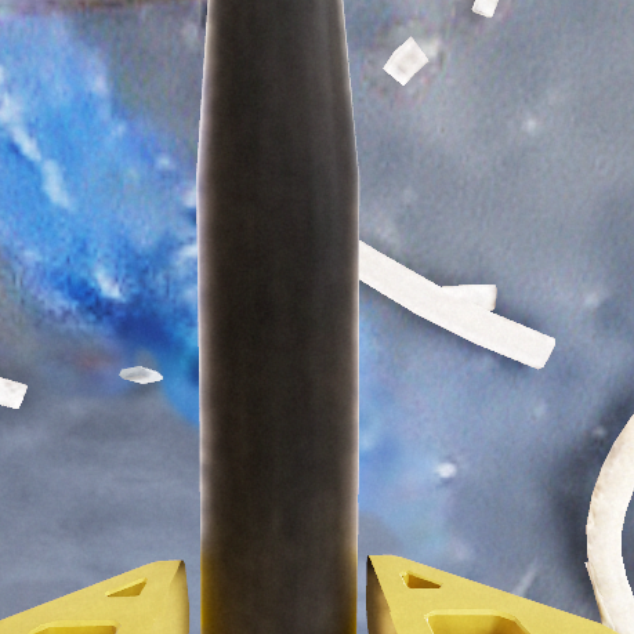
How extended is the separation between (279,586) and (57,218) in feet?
0.37

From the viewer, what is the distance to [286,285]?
6.2 centimetres

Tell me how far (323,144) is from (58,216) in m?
0.10

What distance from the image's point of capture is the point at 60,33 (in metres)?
0.13

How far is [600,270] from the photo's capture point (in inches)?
6.16

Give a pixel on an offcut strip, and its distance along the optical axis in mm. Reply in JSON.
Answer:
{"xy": [427, 296], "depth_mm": 147}

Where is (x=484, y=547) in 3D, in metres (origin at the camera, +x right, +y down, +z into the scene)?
(0.053, 0.074, 0.172)

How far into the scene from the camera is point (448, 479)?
0.543 feet

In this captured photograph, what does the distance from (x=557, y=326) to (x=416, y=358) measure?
0.04 meters

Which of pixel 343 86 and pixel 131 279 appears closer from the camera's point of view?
pixel 343 86

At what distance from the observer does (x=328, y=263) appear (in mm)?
64

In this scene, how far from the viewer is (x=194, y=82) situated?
0.440ft

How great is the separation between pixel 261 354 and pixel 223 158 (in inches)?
0.95

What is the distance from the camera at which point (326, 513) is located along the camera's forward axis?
70mm

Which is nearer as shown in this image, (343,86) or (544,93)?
(343,86)

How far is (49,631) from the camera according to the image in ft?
0.21

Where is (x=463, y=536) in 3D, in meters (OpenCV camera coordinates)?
(0.046, 0.070, 0.170)

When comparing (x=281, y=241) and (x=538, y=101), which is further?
(x=538, y=101)
